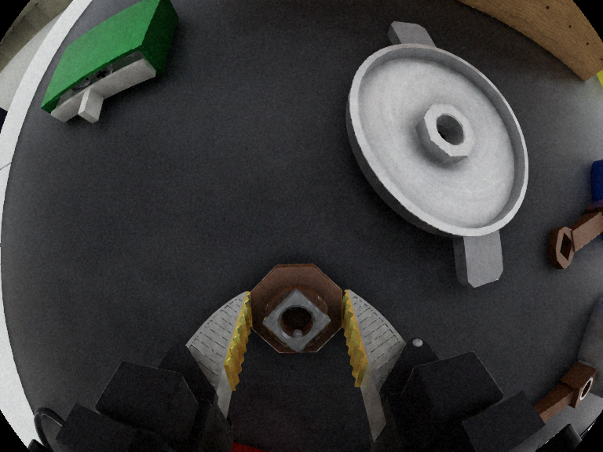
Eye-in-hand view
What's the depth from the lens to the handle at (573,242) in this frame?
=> 106 mm
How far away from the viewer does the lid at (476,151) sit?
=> 114 mm
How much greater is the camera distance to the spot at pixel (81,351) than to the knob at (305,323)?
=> 27 mm
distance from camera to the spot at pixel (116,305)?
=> 123 mm
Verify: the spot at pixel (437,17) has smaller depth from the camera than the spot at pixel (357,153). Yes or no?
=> no
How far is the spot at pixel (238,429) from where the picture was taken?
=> 113 mm
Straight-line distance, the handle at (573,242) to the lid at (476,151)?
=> 129 mm
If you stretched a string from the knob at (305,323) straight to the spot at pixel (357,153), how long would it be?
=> 77 mm
